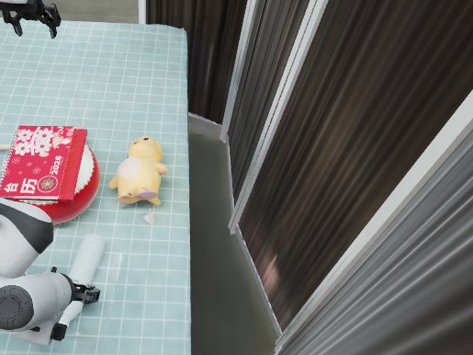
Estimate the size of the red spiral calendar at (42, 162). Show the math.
True size ≈ 18.5 cm
Endpoints: (7, 155), (79, 170)
Size in the image = √((79 − 7)² + (170 − 155)²) = 74 px
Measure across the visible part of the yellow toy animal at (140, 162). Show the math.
True size ≈ 19.3 cm
Endpoints: (132, 203), (146, 136)
Size in the image = √((146 − 132)² + (203 − 136)²) = 68 px
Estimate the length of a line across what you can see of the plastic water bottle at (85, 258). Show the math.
True size ≈ 6.1 cm
Endpoints: (75, 254), (99, 264)
Size in the image = √((99 − 75)² + (264 − 254)²) = 26 px
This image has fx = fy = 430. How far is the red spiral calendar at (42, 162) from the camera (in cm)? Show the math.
Distance from the camera = focal length × true size ÷ size in the image = 430 × 18.5 ÷ 74 = 107.5 cm
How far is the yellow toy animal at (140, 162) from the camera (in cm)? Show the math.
Distance from the camera = focal length × true size ÷ size in the image = 430 × 19.3 ÷ 68 = 122.0 cm
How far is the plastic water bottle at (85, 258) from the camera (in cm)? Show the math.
Distance from the camera = focal length × true size ÷ size in the image = 430 × 6.1 ÷ 26 = 100.9 cm
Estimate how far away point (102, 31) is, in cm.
159.2
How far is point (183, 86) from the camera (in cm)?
145.2
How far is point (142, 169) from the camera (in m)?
1.112
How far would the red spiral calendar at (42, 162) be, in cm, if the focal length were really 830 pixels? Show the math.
Distance from the camera = focal length × true size ÷ size in the image = 830 × 18.5 ÷ 74 = 207.5 cm
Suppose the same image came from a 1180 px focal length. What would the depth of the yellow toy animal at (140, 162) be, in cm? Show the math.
Distance from the camera = focal length × true size ÷ size in the image = 1180 × 19.3 ÷ 68 = 334.9 cm
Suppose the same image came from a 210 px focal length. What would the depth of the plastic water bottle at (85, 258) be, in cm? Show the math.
Distance from the camera = focal length × true size ÷ size in the image = 210 × 6.1 ÷ 26 = 49.3 cm
